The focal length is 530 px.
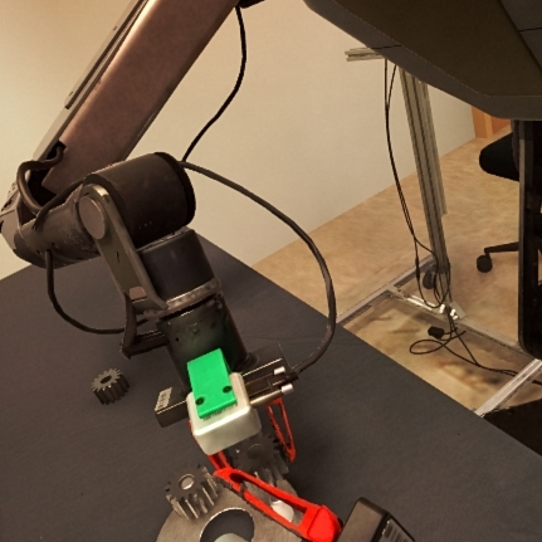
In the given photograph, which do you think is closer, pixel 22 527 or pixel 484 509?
pixel 484 509

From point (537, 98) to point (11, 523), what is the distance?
68.1 centimetres

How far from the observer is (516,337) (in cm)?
178.8

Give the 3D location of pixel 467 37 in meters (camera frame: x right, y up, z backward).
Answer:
(0.161, 0.191, -0.432)

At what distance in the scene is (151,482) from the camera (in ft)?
1.766

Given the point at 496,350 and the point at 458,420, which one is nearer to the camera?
the point at 458,420

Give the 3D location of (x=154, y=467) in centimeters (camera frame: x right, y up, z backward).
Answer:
(-12.4, -20.9, -55.6)

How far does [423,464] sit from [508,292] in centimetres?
174.4

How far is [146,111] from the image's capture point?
593 mm

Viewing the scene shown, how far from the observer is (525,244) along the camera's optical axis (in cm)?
69.5

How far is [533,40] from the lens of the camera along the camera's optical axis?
1.310 feet

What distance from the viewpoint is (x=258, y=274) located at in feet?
2.781

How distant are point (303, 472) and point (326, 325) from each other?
8.79 inches

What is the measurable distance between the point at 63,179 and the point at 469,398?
1.440m

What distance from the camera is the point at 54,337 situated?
90.0cm

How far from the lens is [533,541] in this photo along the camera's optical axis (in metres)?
0.365

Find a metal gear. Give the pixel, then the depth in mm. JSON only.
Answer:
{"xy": [108, 387], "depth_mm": 674}

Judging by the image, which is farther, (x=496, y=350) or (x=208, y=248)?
(x=496, y=350)
